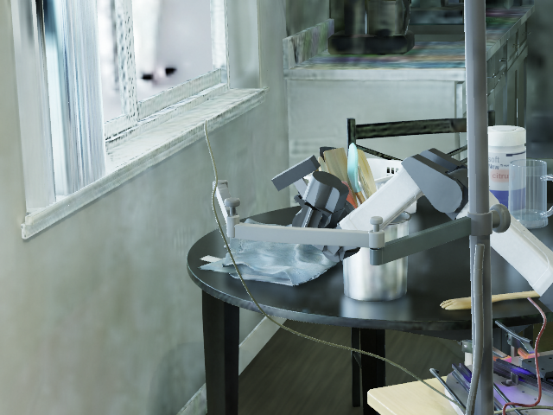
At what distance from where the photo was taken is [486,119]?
193.9 cm

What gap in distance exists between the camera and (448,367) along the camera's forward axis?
14.937 ft

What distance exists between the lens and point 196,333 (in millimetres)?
4139

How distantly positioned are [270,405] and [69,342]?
3.846ft

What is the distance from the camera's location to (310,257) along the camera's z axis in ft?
9.894

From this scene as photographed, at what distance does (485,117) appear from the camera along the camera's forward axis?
193.5 cm

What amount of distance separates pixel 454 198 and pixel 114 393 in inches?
57.81

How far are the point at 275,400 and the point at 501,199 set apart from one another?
4.146 ft

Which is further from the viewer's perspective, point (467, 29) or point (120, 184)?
point (120, 184)

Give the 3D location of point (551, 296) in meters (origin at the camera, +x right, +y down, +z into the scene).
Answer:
(0.452, 0.145, 2.288)

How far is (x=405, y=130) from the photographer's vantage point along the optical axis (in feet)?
13.395

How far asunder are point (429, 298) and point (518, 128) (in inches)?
30.89

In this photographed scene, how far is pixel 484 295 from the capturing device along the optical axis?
1978 mm

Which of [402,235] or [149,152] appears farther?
[149,152]

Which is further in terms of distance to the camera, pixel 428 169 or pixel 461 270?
pixel 461 270

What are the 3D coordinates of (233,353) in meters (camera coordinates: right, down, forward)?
(-0.094, 0.320, 3.064)

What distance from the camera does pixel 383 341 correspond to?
143.91 inches
